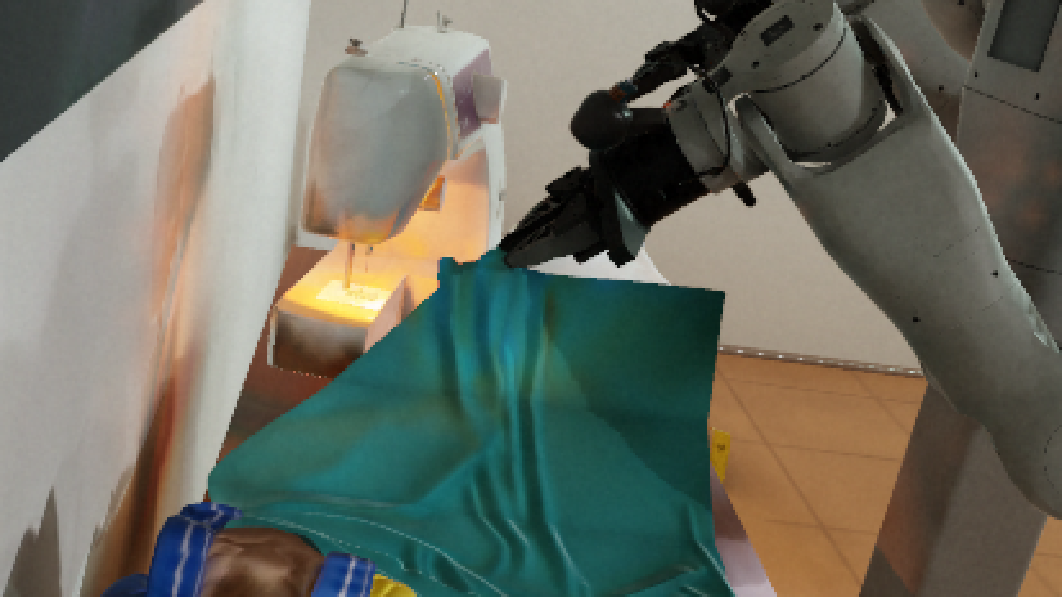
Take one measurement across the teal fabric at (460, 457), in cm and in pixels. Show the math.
Actual span ~ 35.2 cm
Edge pixels: (273, 421), (712, 507)
Span in pixels = sqrt((712 - 273)**2 + (507 - 421)**2) = 447 px
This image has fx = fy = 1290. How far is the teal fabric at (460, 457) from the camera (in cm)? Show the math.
Depth = focal length * actual span / span in pixels = 1290 * 35.2 / 447 = 101.6 cm
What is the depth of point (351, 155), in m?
1.060
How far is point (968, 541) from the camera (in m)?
1.128
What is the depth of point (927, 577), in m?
1.144
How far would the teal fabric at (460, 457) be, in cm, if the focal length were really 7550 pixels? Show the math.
Depth = focal length * actual span / span in pixels = 7550 * 35.2 / 447 = 594.5 cm
